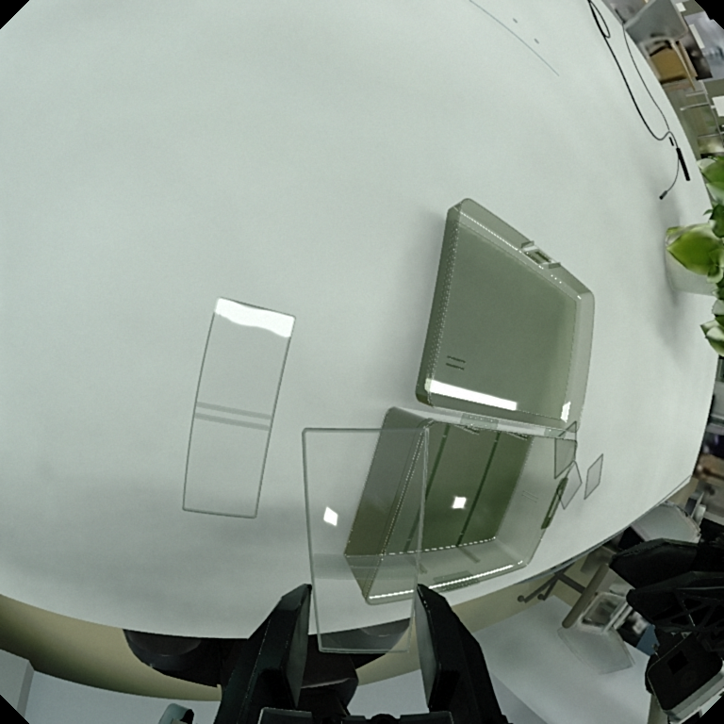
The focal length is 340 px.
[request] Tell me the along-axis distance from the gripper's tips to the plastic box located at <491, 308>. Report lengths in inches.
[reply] 3.4 in or so.
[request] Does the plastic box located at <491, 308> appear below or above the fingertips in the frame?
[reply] The plastic box located at <491, 308> appears above the fingertips in the frame.
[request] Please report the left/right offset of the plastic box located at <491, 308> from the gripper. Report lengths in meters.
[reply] Maybe 0.078 m to the right.
